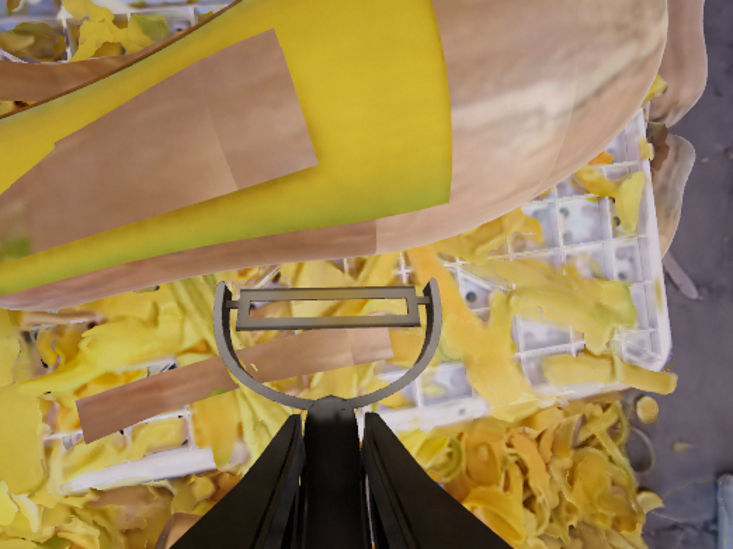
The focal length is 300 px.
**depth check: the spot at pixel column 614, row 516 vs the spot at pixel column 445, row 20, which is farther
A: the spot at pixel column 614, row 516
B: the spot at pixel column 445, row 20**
A

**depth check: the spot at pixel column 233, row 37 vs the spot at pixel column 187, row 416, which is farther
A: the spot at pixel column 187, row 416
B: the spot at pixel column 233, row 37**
A

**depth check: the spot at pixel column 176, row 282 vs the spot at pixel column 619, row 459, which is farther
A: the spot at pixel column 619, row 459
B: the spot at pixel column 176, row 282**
A

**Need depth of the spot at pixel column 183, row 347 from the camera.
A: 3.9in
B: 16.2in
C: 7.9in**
C

